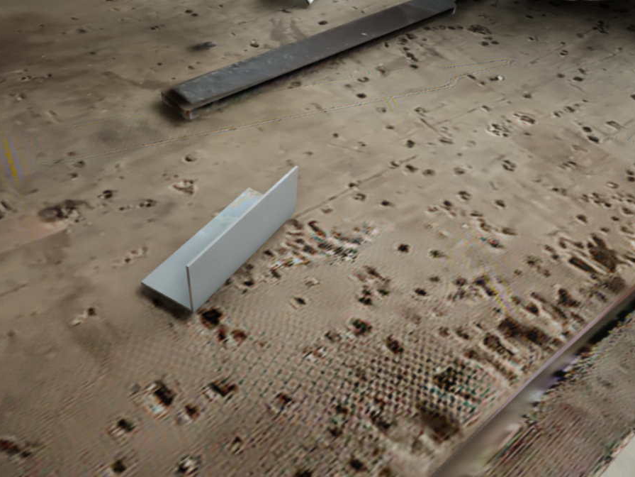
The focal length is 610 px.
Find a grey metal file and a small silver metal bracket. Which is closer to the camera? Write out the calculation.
Grey metal file: at (305, 57), depth: about 24.6 cm
Small silver metal bracket: at (227, 233), depth: about 15.3 cm
Depths: 15.3 < 24.6
Answer: small silver metal bracket
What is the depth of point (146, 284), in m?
0.159
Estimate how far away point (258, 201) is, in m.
0.162
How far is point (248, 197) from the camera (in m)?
0.187
